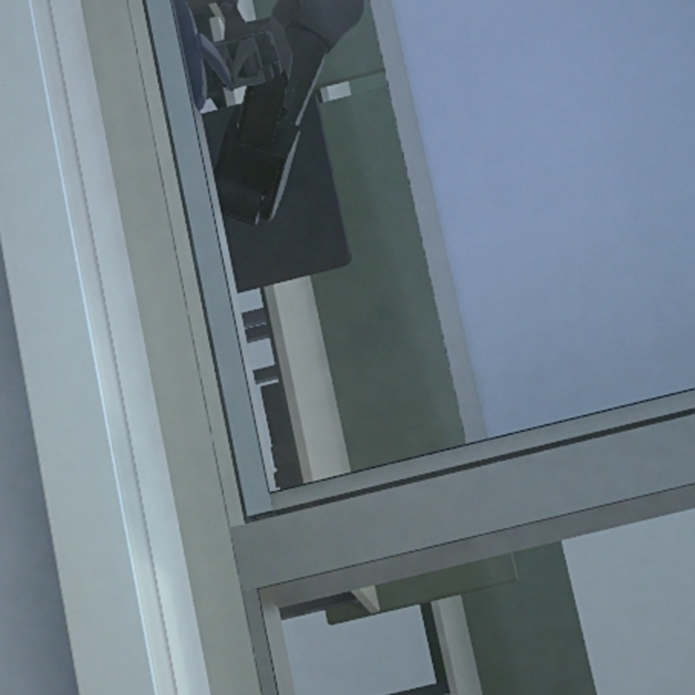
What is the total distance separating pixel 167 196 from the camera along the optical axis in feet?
12.955

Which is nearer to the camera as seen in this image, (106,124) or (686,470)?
(686,470)

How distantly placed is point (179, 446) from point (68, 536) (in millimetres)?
258

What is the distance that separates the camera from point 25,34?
151.74 inches

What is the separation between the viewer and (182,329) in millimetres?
3891

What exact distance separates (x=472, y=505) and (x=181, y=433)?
1.321 feet

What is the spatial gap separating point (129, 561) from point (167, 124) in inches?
26.63

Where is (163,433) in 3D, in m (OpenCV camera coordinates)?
(-0.244, 0.115, 3.856)

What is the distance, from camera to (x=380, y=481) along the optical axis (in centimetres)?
378.4

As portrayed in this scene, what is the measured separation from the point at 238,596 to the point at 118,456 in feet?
0.829

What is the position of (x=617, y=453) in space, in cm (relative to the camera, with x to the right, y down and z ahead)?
(34.6, 13.6, 373.7)

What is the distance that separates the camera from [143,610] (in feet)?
11.854

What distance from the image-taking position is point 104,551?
363.7 cm

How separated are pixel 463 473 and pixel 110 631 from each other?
50.6 cm

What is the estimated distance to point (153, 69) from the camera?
400.5 centimetres

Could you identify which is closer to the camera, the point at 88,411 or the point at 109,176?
the point at 88,411

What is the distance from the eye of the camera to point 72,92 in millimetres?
3915

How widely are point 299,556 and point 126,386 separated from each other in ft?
1.032

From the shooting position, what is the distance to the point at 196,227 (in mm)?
3924

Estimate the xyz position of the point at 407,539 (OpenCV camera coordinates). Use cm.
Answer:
(7.8, 24.7, 375.6)

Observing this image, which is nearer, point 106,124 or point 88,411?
point 88,411
